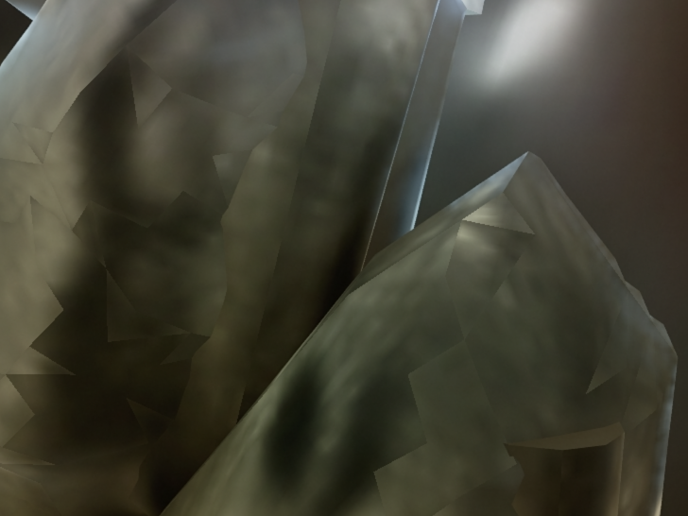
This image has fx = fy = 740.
### Let me know the depth of point (285,20). Report lengths in cm. Return JSON.
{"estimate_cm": 6.2}

### How far back is point (609,163) relative to point (187,243), as seen by the camera in cm? Return JSON.
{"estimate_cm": 4.1}

### Judging by depth only, is point (347,53) nearer to the viewer than point (641,134)? Return JSON.
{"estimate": true}

